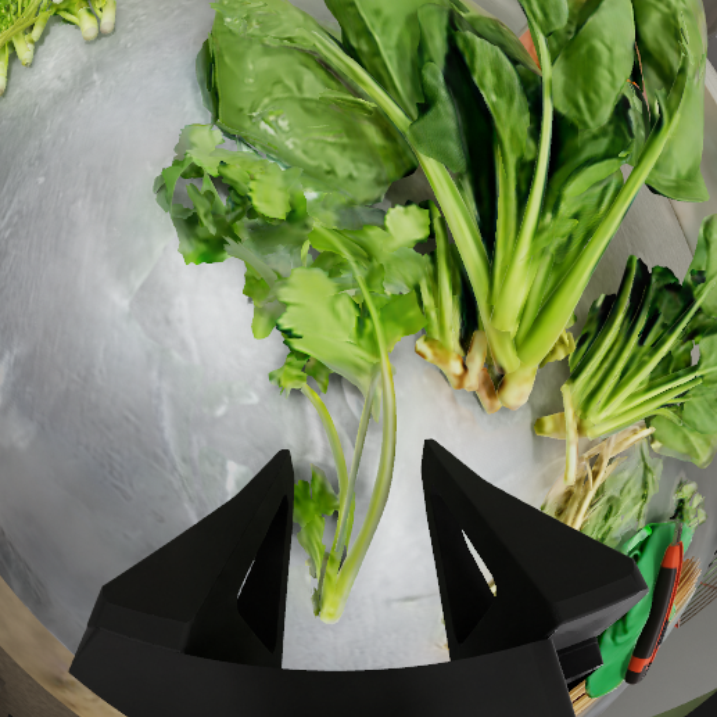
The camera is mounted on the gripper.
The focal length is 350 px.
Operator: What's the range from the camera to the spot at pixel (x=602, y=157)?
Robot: 8.9 cm
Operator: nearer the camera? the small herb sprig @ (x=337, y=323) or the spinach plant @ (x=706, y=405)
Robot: The small herb sprig
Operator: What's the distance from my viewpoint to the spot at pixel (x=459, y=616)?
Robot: 7.4 cm
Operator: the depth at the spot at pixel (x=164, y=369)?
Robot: 12.2 cm
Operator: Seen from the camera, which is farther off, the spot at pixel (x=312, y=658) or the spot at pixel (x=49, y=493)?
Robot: The spot at pixel (x=312, y=658)
